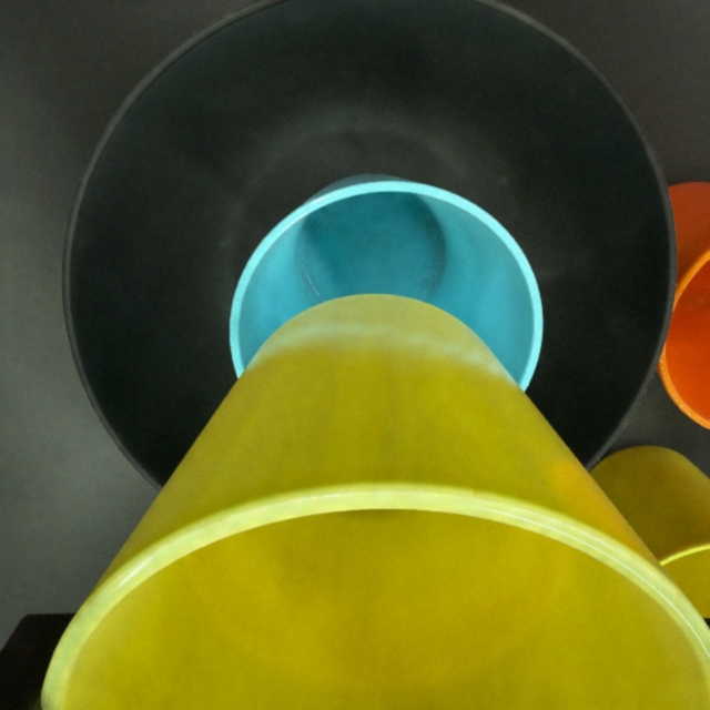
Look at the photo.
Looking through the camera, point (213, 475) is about 7.7 centimeters away.
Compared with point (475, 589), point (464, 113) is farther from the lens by 9.2 centimeters.
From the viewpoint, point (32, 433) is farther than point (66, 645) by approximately 26.0 centimeters.
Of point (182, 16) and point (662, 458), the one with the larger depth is point (662, 458).
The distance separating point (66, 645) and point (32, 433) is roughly 28.6 centimeters.
